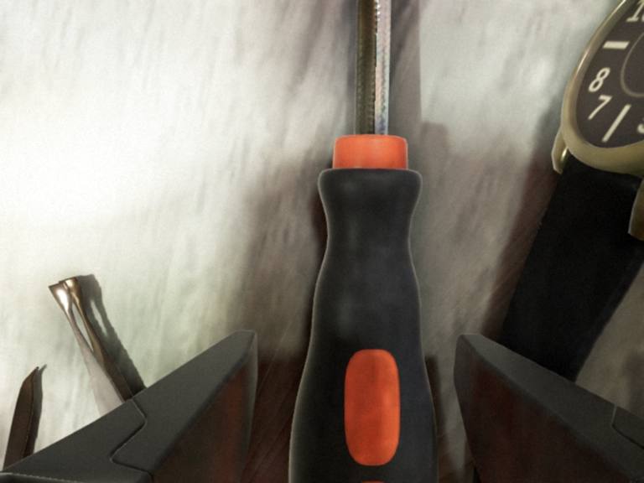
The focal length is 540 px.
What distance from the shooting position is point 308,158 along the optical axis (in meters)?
0.118

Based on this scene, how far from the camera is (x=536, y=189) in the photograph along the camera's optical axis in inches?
4.69

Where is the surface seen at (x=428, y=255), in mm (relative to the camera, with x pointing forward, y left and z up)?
(122, -24, -3)

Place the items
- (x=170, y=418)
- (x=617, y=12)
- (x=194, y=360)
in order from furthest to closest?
(x=617, y=12) > (x=194, y=360) > (x=170, y=418)

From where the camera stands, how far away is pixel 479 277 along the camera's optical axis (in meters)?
0.122

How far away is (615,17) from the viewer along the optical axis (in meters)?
0.108

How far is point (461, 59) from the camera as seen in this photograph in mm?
115

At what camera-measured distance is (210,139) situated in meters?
0.118

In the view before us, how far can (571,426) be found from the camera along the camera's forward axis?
2.60 inches

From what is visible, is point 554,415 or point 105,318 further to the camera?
point 105,318

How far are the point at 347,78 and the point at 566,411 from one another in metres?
0.077

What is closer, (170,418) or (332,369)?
(170,418)

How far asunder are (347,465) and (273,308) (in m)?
0.038

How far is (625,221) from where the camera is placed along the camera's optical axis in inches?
3.61

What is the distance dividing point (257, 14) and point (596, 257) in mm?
82

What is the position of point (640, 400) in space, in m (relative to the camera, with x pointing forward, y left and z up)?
(0.127, -0.074, -0.037)

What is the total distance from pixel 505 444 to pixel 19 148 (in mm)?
113
